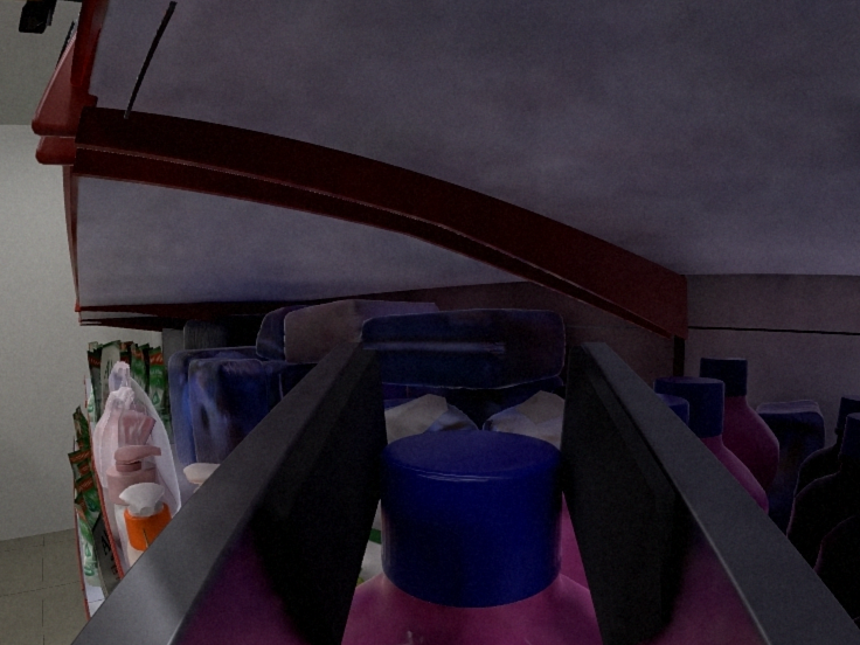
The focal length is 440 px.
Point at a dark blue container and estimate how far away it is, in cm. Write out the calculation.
Pixel: (504, 337)
Edge pixels: (462, 309), (462, 387)
Size in pixels = 387 - 309 = 78 px
Real size: about 7.4 cm
Distance = focal length * real size / size in pixels = 440 * 7.4 / 78 = 41.7 cm
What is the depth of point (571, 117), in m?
0.100
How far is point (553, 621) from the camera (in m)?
0.061
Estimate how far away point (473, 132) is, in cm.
11.2
